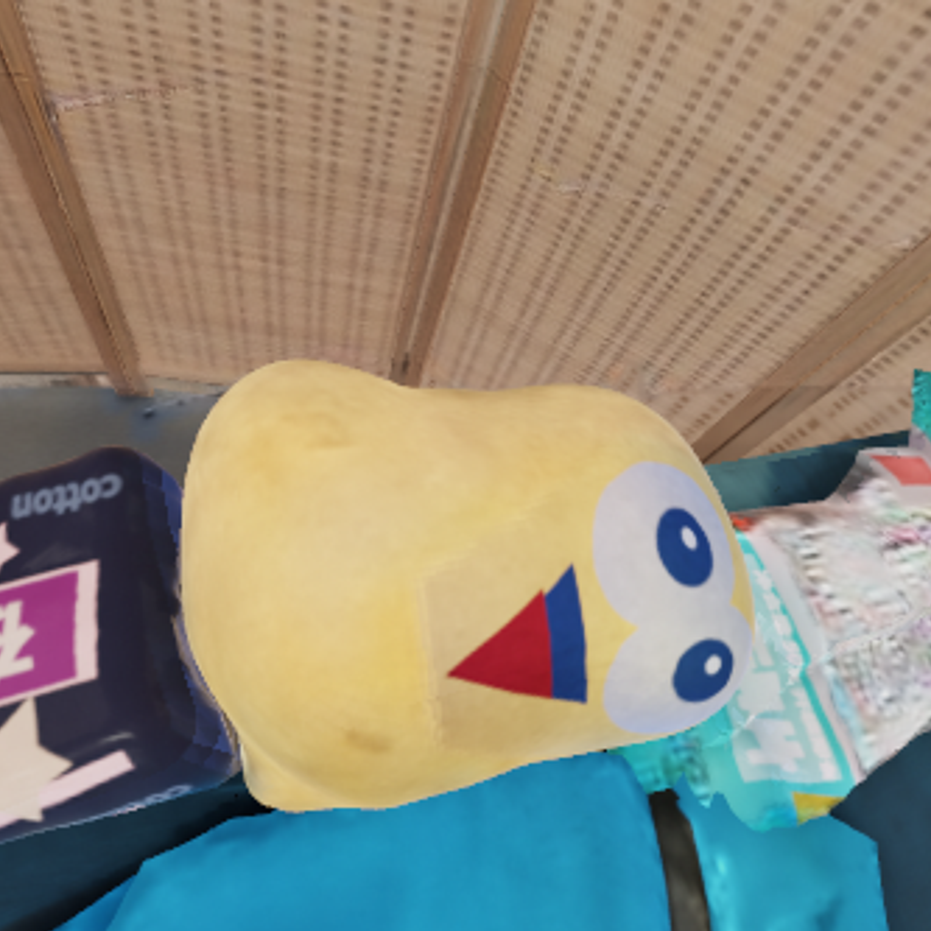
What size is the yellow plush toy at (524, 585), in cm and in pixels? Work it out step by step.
True size: about 13.4 cm
Opposite edges: (182, 585), (752, 585)
Size in pixels = 752 - 182 = 570 px
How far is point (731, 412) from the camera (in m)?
0.795
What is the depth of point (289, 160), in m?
0.712
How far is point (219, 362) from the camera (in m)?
1.042
